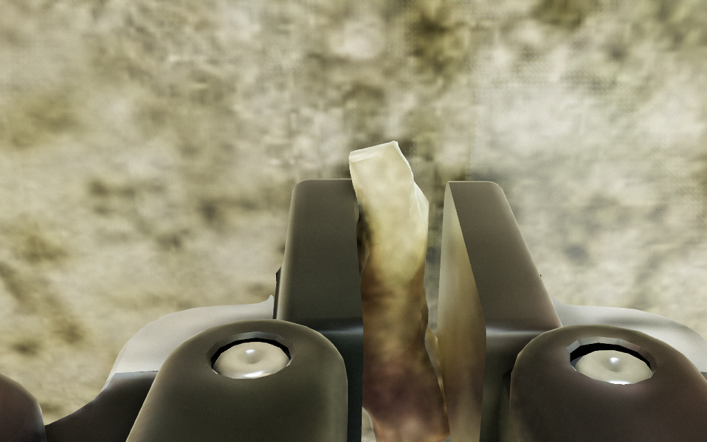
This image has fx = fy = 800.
1. depth of pixel (297, 284)
(Unit: centimetres) No need to be exact. Write numbers in words.
six centimetres
2. How distant is pixel (401, 59) from pixel (433, 364)? (Unit: centimetres) No need to be exact. Write numbers in words.
four centimetres
3. Camera distance of pixel (401, 59)? (Unit: centimetres) No need to be exact. Write numbers in words.
nine centimetres
4. I'd like the distance from the camera to pixel (161, 81). (Unit: centimetres) No need to be exact. Write numbers in words.
ten centimetres
5. Is pixel (433, 364) or is pixel (112, 405) the farther one from the camera?
pixel (433, 364)
6. Distance of pixel (81, 222) from the lens? (Unit: centimetres) No need to be exact. Write numbers in words.
eleven centimetres
7. Distance of pixel (681, 169) from the lens? (Unit: centimetres) No need to be exact. Write numbers in words.
ten centimetres
